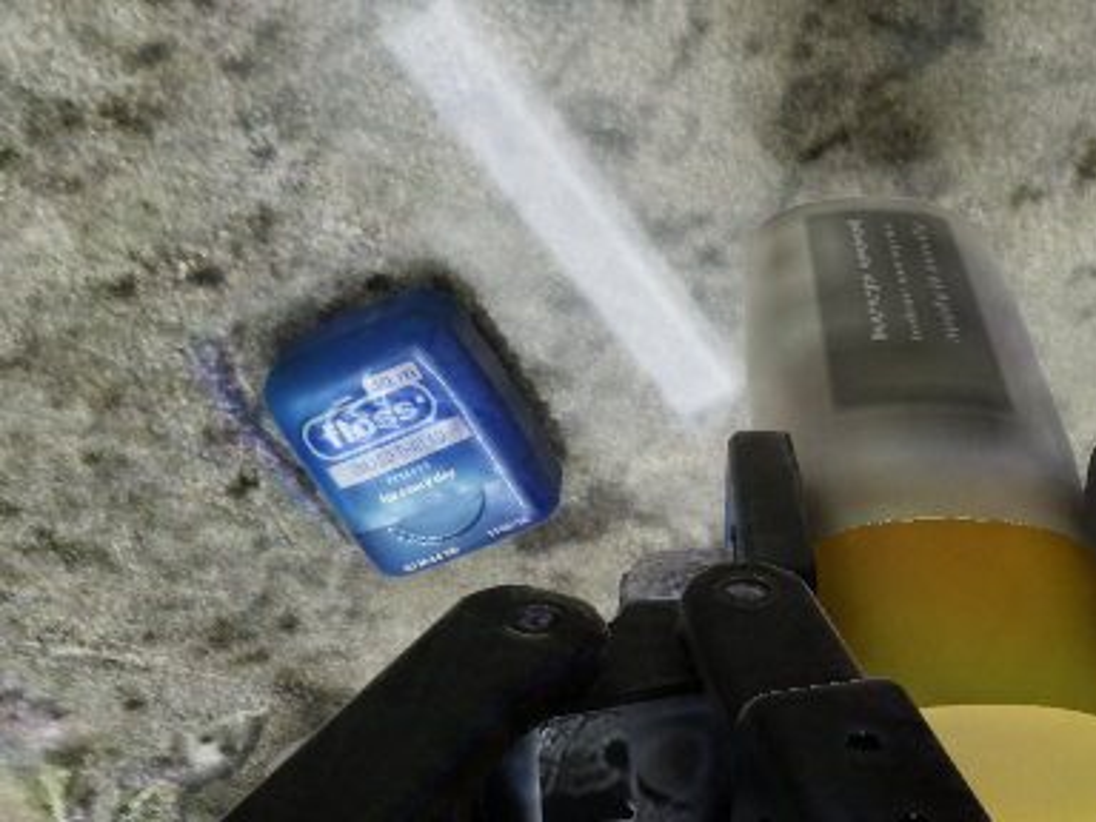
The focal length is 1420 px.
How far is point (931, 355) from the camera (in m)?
0.187
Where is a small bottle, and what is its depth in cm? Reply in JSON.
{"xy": [869, 298], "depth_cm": 20.0}
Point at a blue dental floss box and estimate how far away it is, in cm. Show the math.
Position in the image: (381, 452)
Endpoints: (339, 316), (484, 547)
Size in pixels = √((484 − 339)² + (547 − 316)²) = 273 px
Real size ≈ 5.3 cm
Depth = focal length × real size ÷ size in pixels = 1420 × 5.3 ÷ 273 = 27.6 cm
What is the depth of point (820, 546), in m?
0.159
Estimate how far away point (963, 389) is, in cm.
18.1
